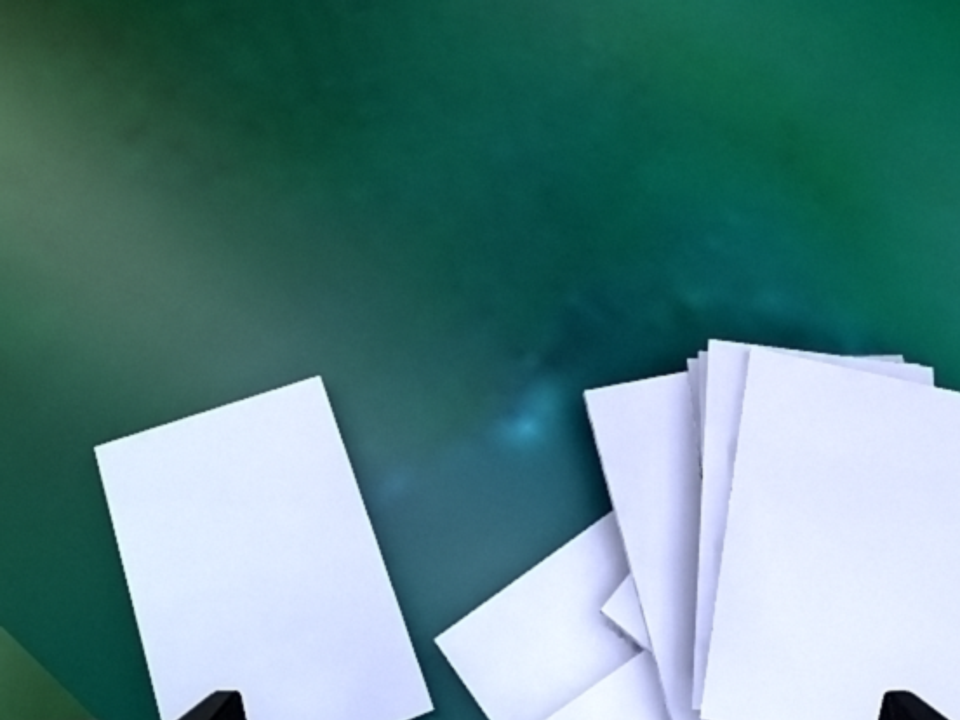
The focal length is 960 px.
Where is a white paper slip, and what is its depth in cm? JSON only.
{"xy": [214, 573], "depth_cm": 21.3}
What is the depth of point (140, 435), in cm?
22.4
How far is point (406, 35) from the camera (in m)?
0.28
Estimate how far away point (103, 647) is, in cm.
20.8
